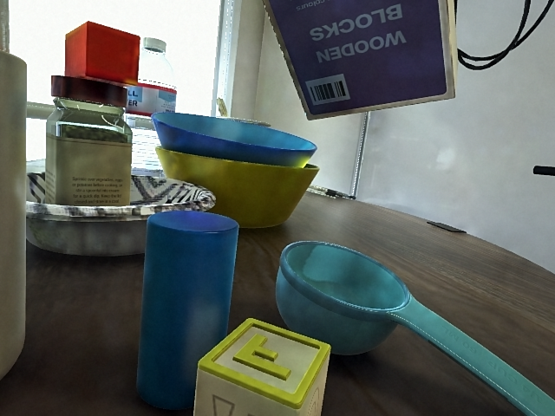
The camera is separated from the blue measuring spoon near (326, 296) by 0.4 feet.
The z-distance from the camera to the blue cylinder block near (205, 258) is 0.4 feet.
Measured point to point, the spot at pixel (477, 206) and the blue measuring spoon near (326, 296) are 5.4 feet apart.
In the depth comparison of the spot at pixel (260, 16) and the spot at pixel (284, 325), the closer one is the spot at pixel (284, 325).
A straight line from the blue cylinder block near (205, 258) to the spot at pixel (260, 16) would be 6.2 feet long.
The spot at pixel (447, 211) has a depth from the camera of 5.2 feet.
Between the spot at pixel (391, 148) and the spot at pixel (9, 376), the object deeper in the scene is the spot at pixel (391, 148).
